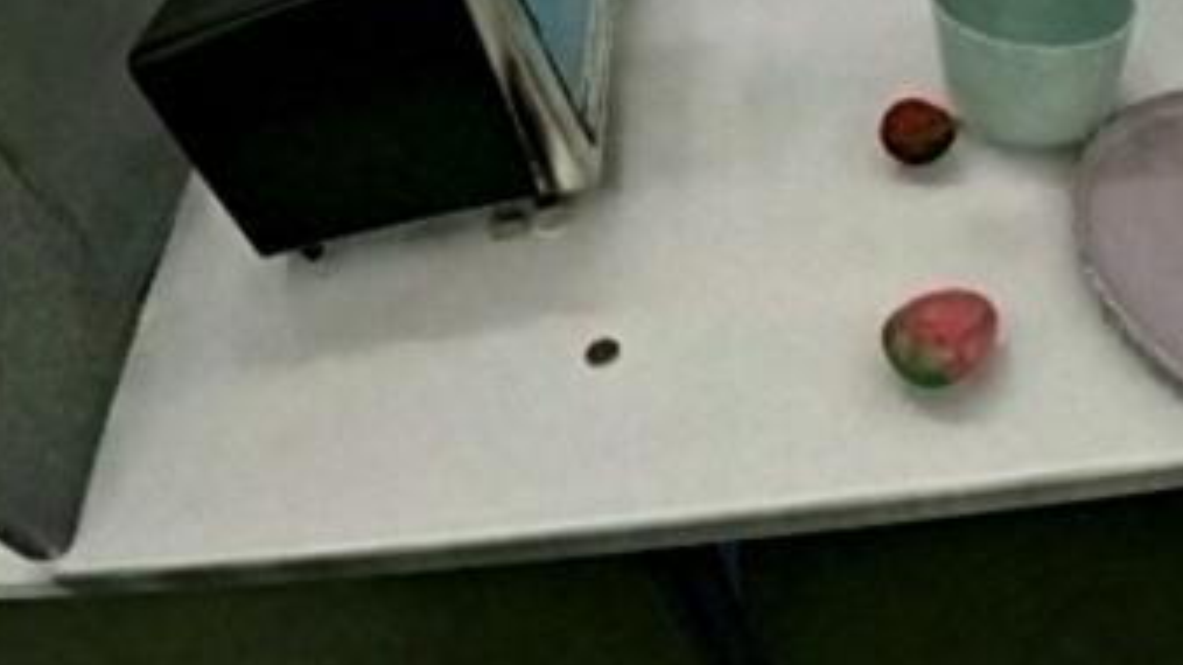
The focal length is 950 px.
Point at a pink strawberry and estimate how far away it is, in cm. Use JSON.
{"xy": [911, 344], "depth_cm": 43.8}
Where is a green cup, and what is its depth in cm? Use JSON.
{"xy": [1076, 19], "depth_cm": 55.0}
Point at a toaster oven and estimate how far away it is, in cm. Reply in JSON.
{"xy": [421, 78], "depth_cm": 47.4}
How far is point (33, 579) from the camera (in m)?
0.510
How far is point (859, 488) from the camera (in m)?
0.445
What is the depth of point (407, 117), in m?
0.496
